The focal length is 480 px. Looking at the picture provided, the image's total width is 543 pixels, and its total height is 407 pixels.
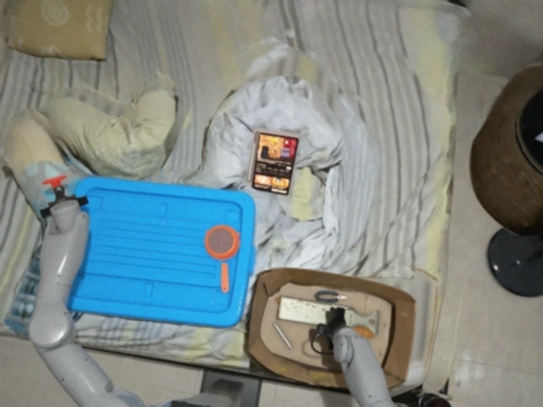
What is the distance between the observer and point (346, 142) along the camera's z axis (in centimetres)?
196.5

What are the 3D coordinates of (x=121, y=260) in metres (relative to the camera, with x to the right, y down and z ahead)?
(-0.554, 0.212, 1.763)

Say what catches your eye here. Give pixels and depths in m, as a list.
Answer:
- orange strainer [222, 237]: 1.733 m
- cream pillow [145, 158]: 1.863 m

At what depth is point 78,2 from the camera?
6.892 ft

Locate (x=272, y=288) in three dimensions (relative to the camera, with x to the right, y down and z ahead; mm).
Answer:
(4, 301, 1680)

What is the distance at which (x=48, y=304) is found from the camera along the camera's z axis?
3.972 feet

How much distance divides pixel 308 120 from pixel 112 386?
3.781ft

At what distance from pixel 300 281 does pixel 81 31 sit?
1441mm

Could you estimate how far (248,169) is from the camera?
6.303 ft

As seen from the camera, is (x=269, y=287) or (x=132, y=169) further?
(x=132, y=169)

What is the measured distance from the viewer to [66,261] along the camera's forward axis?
126.7cm

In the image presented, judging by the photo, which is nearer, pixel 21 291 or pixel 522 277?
pixel 21 291

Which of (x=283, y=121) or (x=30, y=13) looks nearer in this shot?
(x=283, y=121)

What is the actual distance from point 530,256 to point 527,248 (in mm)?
75

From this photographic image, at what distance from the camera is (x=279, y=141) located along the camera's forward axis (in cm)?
187.1

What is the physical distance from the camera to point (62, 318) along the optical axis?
1197mm

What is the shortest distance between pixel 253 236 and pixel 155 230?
0.368m

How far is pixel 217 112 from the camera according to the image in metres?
1.964
